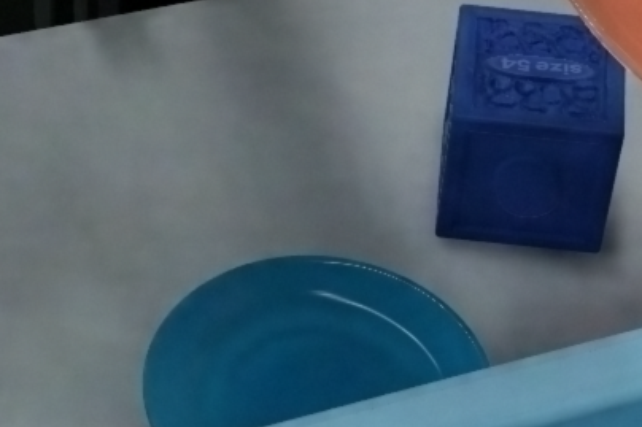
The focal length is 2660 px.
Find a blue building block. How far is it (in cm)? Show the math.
Location: (506, 123)
Edge pixels: (521, 245), (545, 12)
Size in pixels = √((545 − 521)² + (245 − 12)²) = 234 px
Physical size ≈ 7.4 cm
Depth = focal length × physical size ÷ size in pixels = 2660 × 7.4 ÷ 234 = 84.1 cm
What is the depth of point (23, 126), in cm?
86.6
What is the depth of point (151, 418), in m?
0.724
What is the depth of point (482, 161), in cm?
82.3
